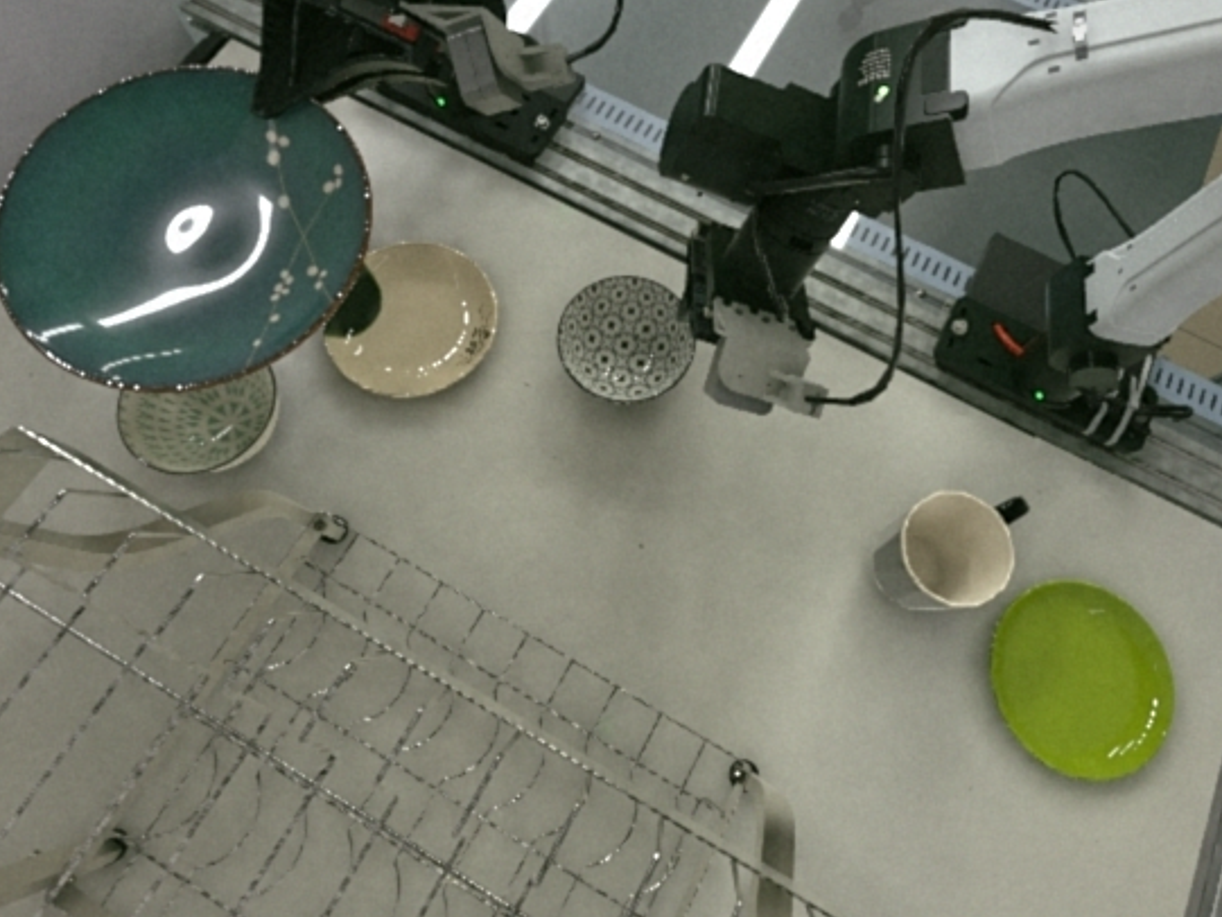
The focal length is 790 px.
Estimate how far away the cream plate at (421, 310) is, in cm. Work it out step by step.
Physical size ≈ 14.7 cm
Edges: (372, 390), (458, 252)
Apparent size = sqrt((458 - 372)^2 + (390 - 252)^2) = 163 px
Depth = focal length * physical size / apparent size = 790 * 14.7 / 163 = 71.2 cm
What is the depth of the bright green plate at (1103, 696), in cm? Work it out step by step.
Physical size ≈ 15.3 cm
Edges: (1081, 580), (1081, 778)
Apparent size = 778 - 580 = 198 px
Depth = focal length * physical size / apparent size = 790 * 15.3 / 198 = 61.0 cm
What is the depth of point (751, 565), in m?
0.670
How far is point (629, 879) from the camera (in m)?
0.587
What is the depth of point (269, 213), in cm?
50.3
